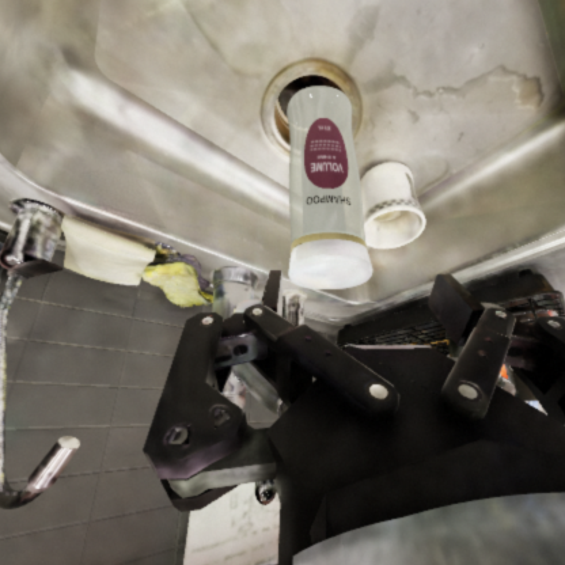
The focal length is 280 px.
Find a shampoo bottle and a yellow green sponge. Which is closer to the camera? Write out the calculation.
Shampoo bottle: pixel (323, 140), depth ≈ 25.5 cm
Yellow green sponge: pixel (185, 268), depth ≈ 33.2 cm
Depths: 25.5 < 33.2
Closer to the camera: shampoo bottle
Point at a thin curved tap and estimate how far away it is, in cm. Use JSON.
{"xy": [3, 492], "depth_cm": 15.4}
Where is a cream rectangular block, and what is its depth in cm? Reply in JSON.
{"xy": [87, 250], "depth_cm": 27.4}
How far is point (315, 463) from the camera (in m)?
0.065
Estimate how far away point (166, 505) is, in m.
0.362
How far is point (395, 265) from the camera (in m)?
0.478
